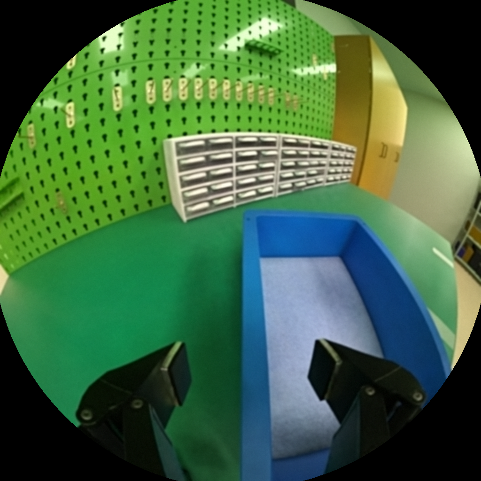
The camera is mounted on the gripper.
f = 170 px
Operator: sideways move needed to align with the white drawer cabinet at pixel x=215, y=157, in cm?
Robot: left: 7 centimeters
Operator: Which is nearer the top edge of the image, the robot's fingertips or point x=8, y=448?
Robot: the robot's fingertips
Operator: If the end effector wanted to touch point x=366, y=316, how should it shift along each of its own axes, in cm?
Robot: right: 20 centimeters; down: 6 centimeters; forward: 14 centimeters
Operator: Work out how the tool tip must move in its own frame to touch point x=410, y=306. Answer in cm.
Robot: right: 21 centimeters; down: 2 centimeters; forward: 6 centimeters
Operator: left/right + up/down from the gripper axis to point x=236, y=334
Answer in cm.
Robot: left: 1 centimeter, down: 6 centimeters
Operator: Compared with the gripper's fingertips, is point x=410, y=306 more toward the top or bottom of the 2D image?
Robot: top
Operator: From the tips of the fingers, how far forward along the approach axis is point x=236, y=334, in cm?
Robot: about 14 centimeters
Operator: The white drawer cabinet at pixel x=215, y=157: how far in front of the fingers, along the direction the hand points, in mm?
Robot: about 307 millimeters
